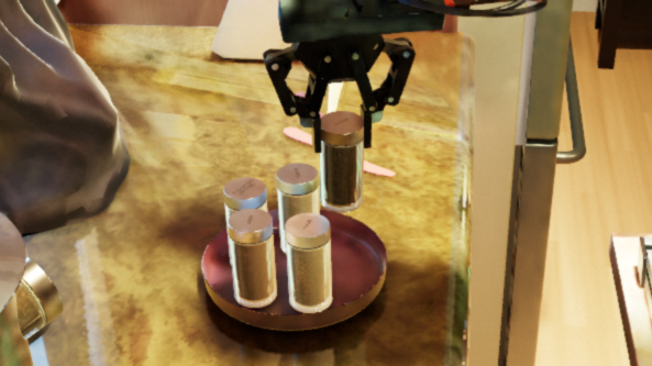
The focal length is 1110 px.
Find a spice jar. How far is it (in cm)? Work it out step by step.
Pixel: (341, 189)
Endpoints: (319, 175), (363, 175)
Span in the image = 363 - 319 = 44 px
Real span ~ 4.2 cm
Distance = focal length * real span / span in the image = 1110 * 4.2 / 44 = 106.0 cm
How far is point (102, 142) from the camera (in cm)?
131.6
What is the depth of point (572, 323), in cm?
251.0
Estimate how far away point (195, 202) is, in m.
1.28
